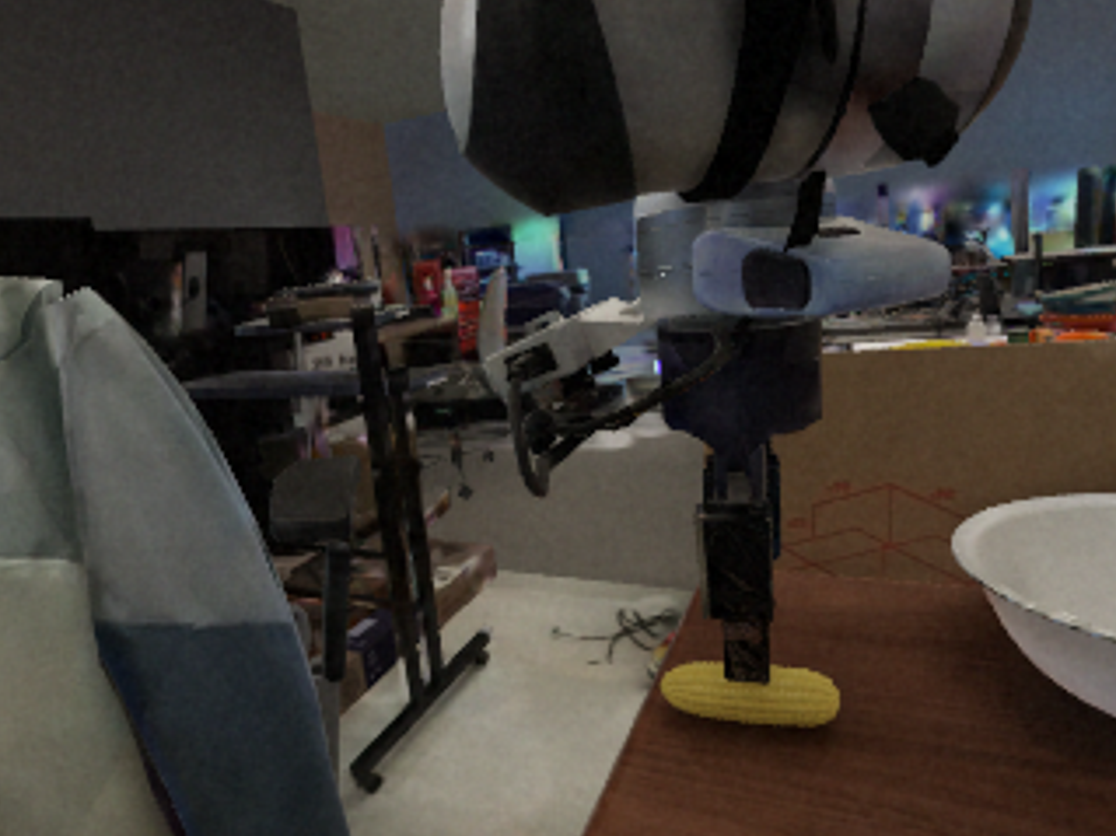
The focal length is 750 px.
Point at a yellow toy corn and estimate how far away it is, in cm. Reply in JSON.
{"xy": [690, 690], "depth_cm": 39.8}
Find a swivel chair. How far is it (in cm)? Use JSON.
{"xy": [299, 508], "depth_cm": 78.2}
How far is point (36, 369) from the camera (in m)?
0.501
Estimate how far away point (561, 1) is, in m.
0.196
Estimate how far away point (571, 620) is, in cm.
213.6
